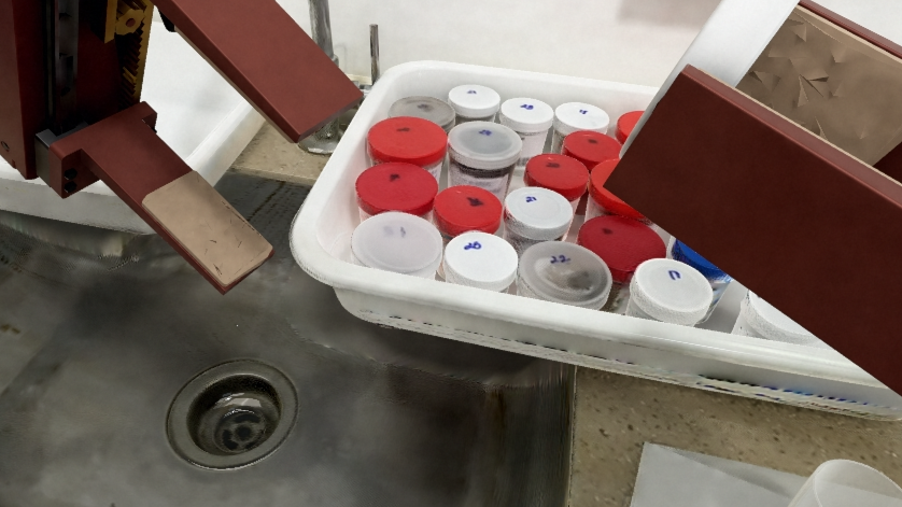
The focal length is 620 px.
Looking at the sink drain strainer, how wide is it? I'd put it at 9.4 centimeters.
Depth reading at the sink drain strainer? Looks like 48.1 centimeters.
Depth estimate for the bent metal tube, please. That's 46.4 centimeters.
